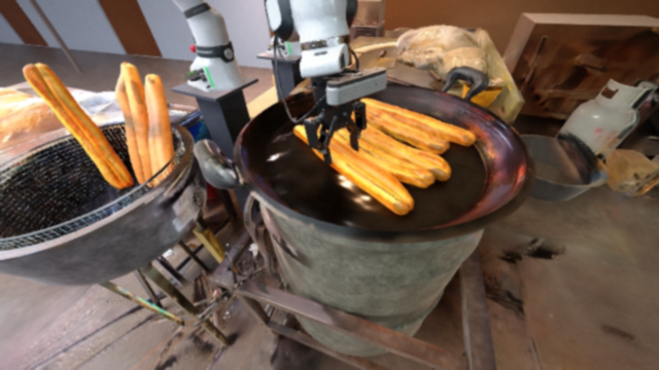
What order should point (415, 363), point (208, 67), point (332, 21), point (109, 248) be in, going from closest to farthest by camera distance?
1. point (332, 21)
2. point (109, 248)
3. point (208, 67)
4. point (415, 363)

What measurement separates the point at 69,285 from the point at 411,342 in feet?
2.403

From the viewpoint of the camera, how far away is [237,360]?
37.97 inches

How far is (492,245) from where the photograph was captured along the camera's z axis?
1.337 m

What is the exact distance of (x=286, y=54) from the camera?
3.859 feet

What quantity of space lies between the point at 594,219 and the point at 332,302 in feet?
6.187

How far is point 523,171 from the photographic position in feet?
1.376

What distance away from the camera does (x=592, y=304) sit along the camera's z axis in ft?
3.588

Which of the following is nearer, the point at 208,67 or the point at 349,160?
the point at 349,160

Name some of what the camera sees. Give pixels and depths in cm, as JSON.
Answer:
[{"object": "wire mesh draining basket", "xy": [110, 191], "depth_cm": 74.7}, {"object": "rusty drum stove", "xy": [386, 296], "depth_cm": 47.2}, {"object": "fried dough stick", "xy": [402, 202], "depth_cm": 41.2}]

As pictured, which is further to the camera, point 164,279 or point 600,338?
point 600,338

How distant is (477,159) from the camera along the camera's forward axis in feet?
1.756

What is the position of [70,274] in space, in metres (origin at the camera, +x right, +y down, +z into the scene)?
(-0.521, 0.181, 0.470)

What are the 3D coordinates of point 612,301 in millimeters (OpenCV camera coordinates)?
(1331, 550, 1102)

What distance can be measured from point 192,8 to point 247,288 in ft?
2.705

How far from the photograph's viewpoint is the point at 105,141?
0.689 metres

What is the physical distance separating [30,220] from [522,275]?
190.9 cm

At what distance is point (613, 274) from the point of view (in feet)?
3.923
